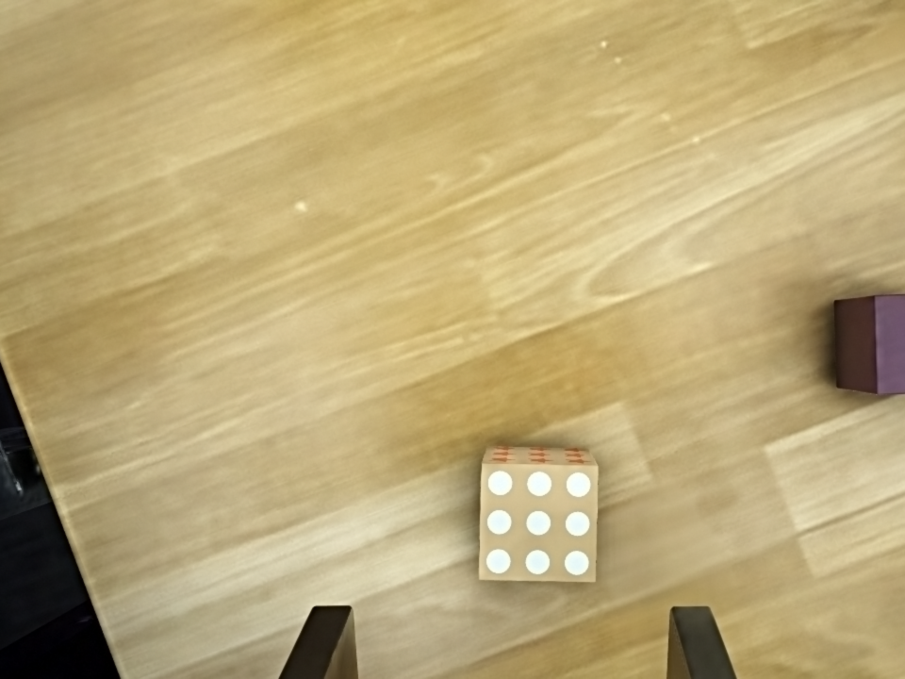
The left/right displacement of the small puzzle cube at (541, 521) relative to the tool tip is 0.6 cm right.
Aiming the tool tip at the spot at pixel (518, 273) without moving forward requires 0.0 cm right and 5.8 cm up.
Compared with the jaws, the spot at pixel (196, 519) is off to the left.
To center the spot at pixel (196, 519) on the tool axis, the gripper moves 9.2 cm left and 1.1 cm down.
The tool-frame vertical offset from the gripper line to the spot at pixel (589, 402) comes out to 2.2 cm up.
